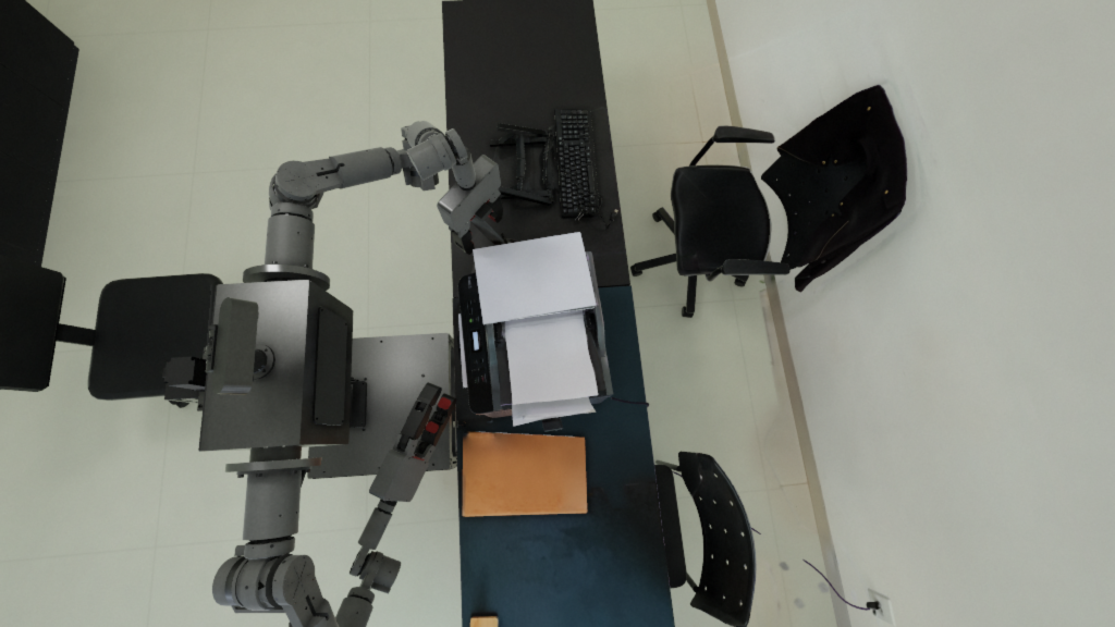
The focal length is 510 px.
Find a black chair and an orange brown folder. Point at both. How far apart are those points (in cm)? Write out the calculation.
Black chair: pixel (742, 555), depth: about 143.9 cm
Orange brown folder: pixel (512, 470), depth: about 152.6 cm
Difference across the image: about 69.3 cm
Depth difference = 152.6 - 143.9 = 8.7 cm
Straight-line distance = sqrt(difference across the image^2 + depth difference^2) = sqrt(69.3^2 + 8.7^2) = 69.8 cm
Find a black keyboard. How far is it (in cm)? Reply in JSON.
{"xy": [585, 173], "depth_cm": 177.6}
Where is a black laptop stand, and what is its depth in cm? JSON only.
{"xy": [533, 197], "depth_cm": 170.8}
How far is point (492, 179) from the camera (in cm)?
126.2
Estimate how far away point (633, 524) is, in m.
1.51
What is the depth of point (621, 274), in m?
1.71
